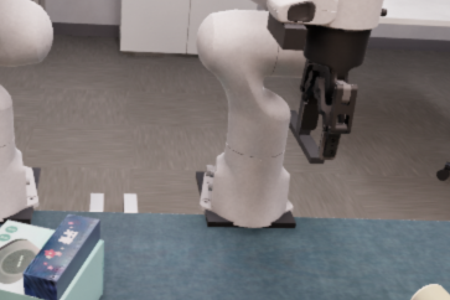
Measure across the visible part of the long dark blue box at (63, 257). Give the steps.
Actual size ~ 6.0 cm
Opposite edges: (44, 245), (80, 268)
Apparent size = sqrt((80 - 44)**2 + (268 - 245)**2) = 43 px
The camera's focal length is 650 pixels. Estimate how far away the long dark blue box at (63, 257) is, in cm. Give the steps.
Depth = focal length * actual size / apparent size = 650 * 6.0 / 43 = 90.7 cm
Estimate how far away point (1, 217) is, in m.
1.19
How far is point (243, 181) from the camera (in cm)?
120.1
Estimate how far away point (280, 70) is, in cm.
110.4
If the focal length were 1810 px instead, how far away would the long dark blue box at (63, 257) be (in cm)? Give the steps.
Depth = focal length * actual size / apparent size = 1810 * 6.0 / 43 = 252.6 cm
